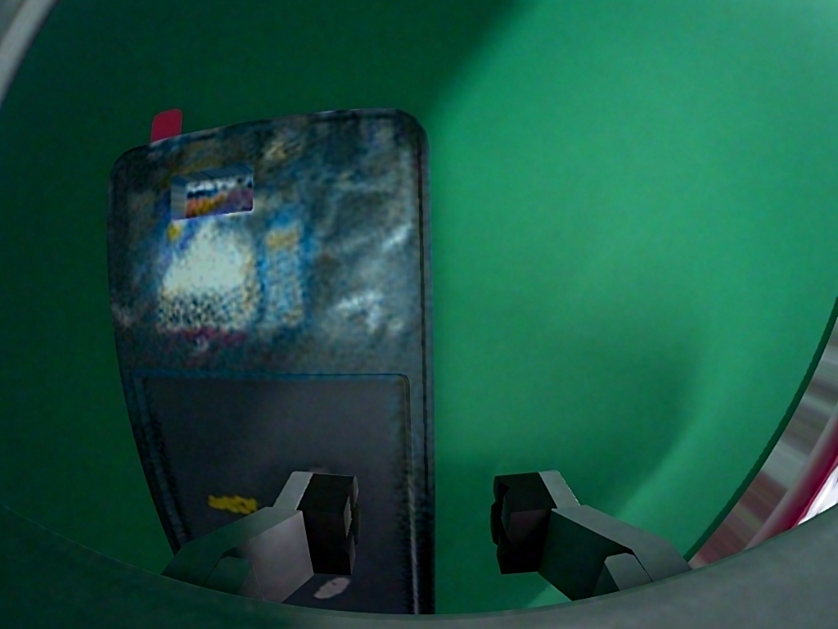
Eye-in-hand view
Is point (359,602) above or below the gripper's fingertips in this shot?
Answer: In the shot, point (359,602) is below the gripper's fingertips.
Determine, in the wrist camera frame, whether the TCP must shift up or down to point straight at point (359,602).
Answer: Down, in the image.
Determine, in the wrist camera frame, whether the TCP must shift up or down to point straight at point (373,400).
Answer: Up, in the image.
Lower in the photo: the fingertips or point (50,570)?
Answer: Point (50,570) is lower in the photo.
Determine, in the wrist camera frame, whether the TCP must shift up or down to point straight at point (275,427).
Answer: Up, in the image.
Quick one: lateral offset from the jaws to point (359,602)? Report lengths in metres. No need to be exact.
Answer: Best guess: 0.02 m to the left.
